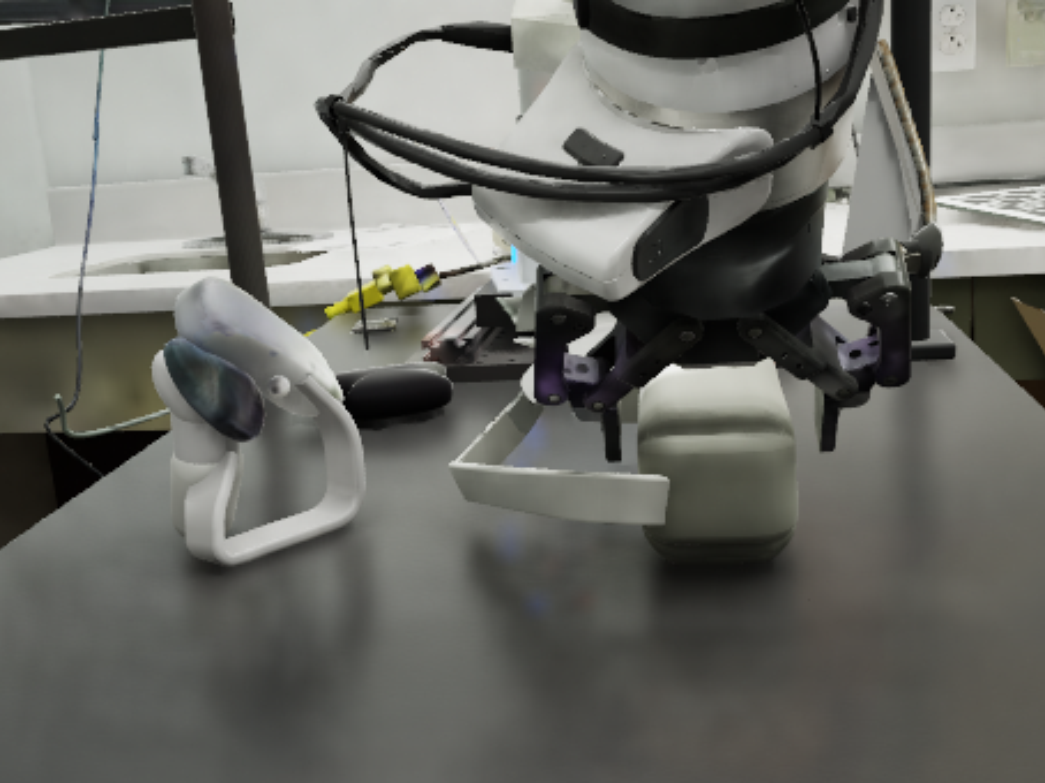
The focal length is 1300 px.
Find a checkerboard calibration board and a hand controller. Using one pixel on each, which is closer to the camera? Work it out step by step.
Checkerboard calibration board: at (1036, 201), depth ≈ 160.0 cm
Hand controller: at (208, 394), depth ≈ 61.6 cm
Comparison: 61.6 < 160.0
Closer to the camera: hand controller
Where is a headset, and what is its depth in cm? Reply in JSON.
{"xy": [723, 487], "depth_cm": 54.7}
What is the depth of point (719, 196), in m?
0.397
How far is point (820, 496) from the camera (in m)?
0.666
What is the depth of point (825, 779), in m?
0.399
